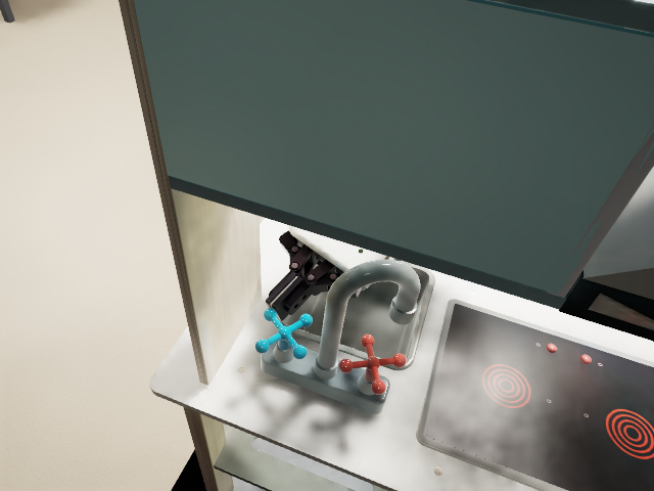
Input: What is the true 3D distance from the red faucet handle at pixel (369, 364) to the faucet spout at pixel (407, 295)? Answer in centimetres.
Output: 8.0 centimeters.
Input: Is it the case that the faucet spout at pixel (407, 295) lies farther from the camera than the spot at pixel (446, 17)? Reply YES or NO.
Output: YES.
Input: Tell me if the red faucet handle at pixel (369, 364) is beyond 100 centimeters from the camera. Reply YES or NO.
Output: NO.
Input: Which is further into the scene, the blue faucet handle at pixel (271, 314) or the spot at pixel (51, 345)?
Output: The spot at pixel (51, 345).
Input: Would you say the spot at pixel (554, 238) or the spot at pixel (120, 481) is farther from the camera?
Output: The spot at pixel (120, 481).
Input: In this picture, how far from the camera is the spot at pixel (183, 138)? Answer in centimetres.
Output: 26.9 centimeters.
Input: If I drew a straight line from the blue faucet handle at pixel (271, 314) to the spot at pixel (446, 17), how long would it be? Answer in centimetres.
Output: 33.1 centimeters.
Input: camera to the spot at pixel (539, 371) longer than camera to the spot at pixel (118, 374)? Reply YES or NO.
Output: NO.
